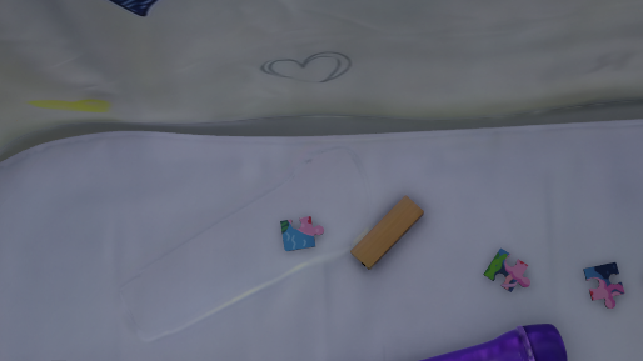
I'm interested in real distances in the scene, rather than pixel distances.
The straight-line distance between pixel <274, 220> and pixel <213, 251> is 7 centimetres.
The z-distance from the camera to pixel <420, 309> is 88 centimetres.
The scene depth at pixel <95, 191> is 93 centimetres.
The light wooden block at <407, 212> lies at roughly 88 centimetres from the camera.
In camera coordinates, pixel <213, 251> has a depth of 91 centimetres.
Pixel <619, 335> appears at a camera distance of 86 centimetres.
